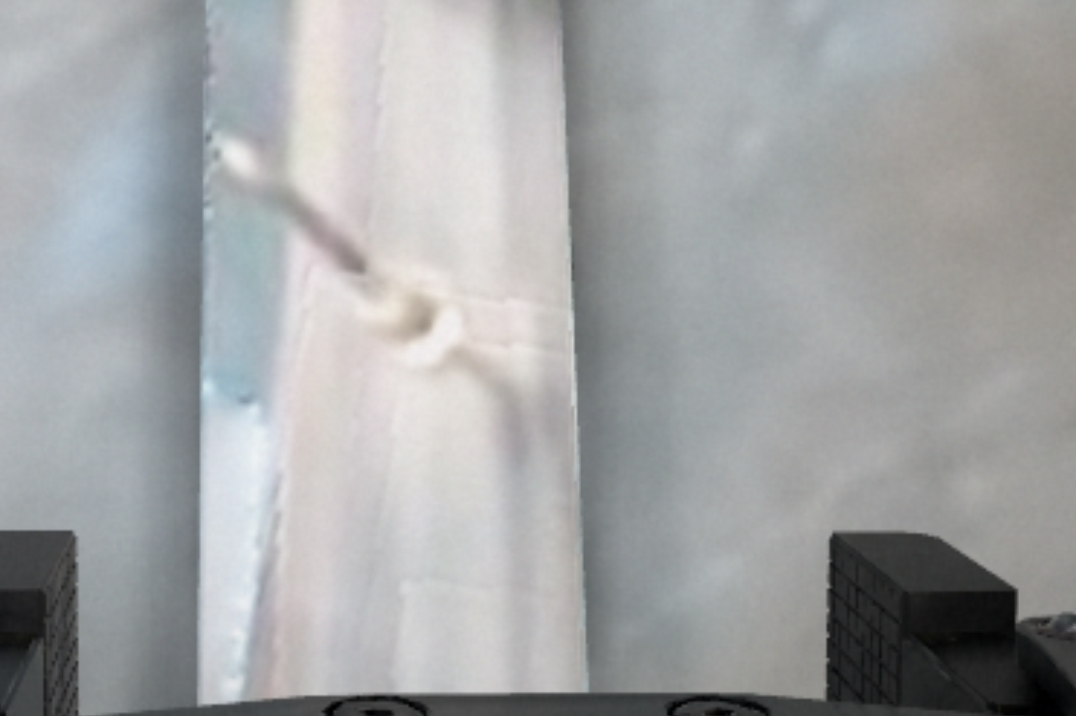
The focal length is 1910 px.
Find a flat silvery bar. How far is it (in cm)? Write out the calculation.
Location: (384, 247)
Endpoints: (203, 300), (571, 286)
Apparent span = √((571 − 203)² + (300 − 286)²) = 368 px
Real span ≈ 3.4 cm
Depth = focal length × real span / apparent span = 1910 × 3.4 / 368 = 17.6 cm
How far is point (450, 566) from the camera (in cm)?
16.5
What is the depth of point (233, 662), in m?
0.162
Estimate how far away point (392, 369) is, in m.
0.172
